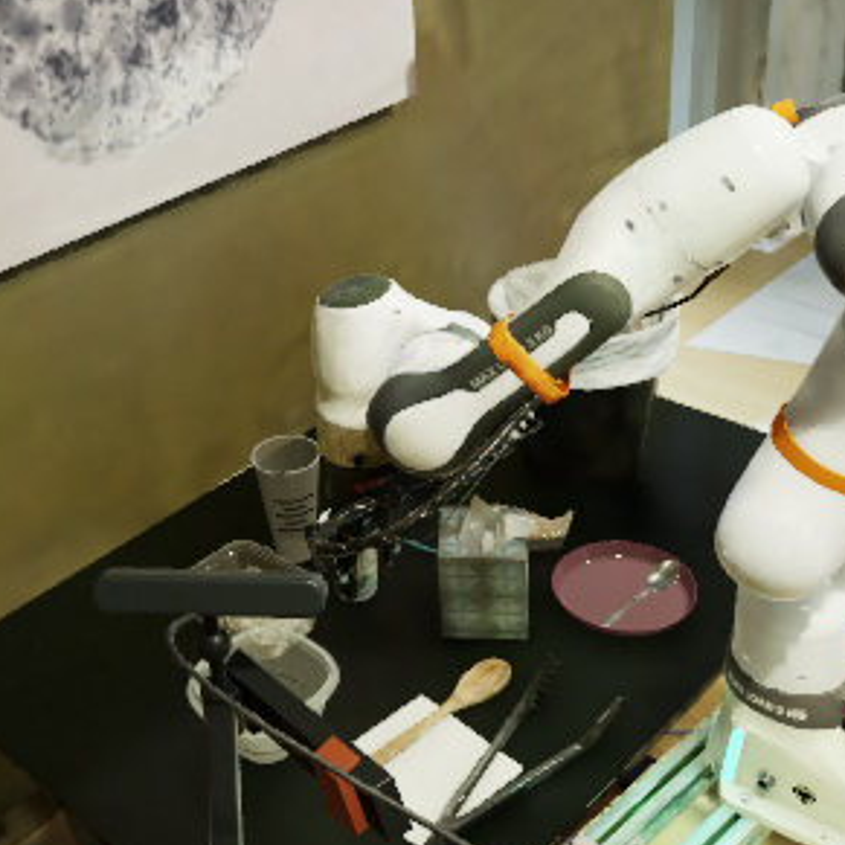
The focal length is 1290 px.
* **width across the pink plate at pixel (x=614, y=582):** 0.19 m
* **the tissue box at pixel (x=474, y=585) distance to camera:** 1.66 m
